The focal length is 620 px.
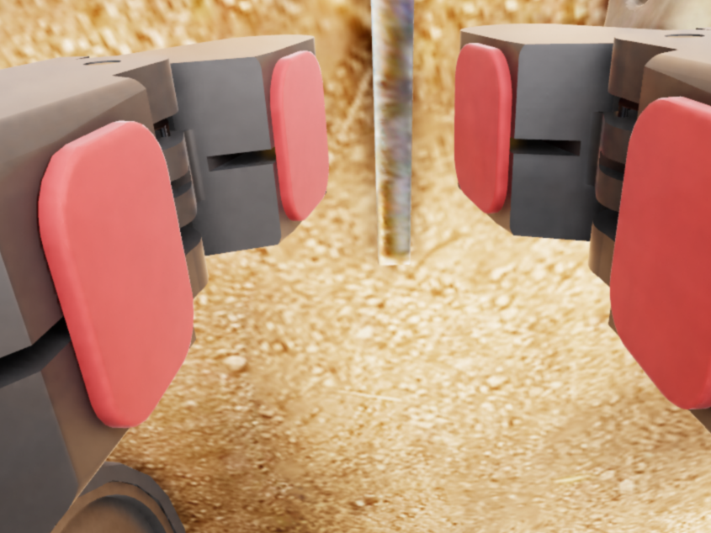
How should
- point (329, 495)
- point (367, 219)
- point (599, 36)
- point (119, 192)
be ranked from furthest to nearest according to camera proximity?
point (329, 495)
point (367, 219)
point (599, 36)
point (119, 192)

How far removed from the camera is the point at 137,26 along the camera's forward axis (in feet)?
0.595

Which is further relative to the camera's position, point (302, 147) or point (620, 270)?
point (302, 147)

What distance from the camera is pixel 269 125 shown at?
12.3cm

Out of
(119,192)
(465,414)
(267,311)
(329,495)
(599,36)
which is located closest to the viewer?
(119,192)

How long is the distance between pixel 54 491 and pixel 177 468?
276 millimetres

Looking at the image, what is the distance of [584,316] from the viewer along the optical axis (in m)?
0.249

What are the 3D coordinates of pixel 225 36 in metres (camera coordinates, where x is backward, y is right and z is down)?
(-0.182, -0.037, -0.066)

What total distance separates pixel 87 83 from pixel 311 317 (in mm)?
176

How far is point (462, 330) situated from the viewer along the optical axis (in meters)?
0.255

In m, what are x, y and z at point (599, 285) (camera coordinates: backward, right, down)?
(-0.238, 0.094, 0.007)

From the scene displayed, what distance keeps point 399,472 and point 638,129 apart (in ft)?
0.892

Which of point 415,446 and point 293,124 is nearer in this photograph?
point 293,124

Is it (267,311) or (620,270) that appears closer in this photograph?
(620,270)

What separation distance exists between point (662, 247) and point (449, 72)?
0.127 meters

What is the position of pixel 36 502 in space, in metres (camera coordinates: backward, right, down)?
(-0.064, -0.033, 0.024)

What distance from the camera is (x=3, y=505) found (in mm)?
62

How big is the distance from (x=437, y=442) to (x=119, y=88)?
0.850ft

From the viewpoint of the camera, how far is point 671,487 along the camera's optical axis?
1.075ft

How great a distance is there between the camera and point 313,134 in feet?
0.468

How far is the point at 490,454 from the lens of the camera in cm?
30.9

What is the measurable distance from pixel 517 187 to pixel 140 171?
0.077 metres

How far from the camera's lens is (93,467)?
7.0cm
